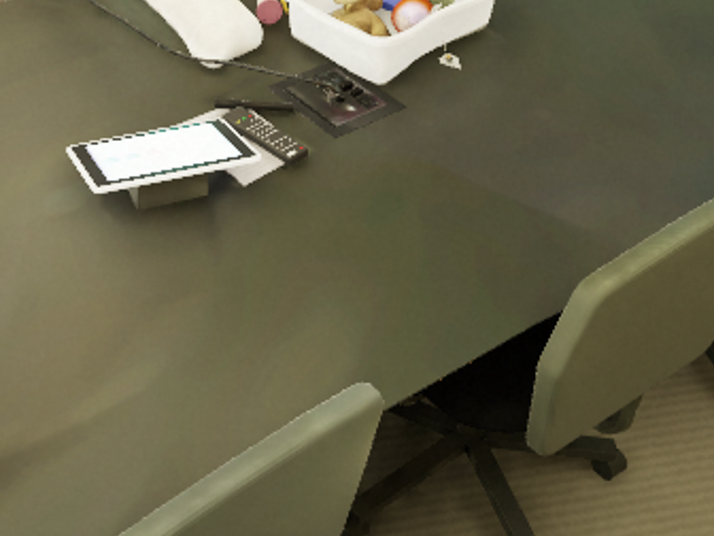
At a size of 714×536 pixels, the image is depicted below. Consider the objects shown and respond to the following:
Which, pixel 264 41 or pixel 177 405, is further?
pixel 264 41

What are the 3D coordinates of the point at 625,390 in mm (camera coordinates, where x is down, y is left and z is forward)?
(182, -399, 1778)

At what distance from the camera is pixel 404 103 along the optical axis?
2028 mm

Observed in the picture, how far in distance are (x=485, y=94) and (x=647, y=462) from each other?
0.87 m

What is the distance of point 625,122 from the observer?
2033mm

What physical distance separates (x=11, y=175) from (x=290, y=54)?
58.8cm

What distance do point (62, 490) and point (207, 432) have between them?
0.634 ft

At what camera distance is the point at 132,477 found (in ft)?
4.55

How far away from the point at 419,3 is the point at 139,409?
3.351 ft

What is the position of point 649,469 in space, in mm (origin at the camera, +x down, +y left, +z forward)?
(406, -588, 2414)

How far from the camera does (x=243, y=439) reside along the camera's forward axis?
4.745ft

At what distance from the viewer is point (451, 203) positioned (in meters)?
1.83

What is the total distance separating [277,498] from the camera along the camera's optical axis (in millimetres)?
1322

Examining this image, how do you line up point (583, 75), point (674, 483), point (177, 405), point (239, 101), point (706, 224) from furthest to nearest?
point (674, 483) > point (583, 75) > point (239, 101) > point (706, 224) > point (177, 405)

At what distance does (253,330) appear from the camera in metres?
1.59

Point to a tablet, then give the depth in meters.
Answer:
(211, 145), 1.791 meters

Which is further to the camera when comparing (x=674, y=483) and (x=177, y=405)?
(x=674, y=483)

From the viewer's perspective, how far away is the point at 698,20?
2.31 metres
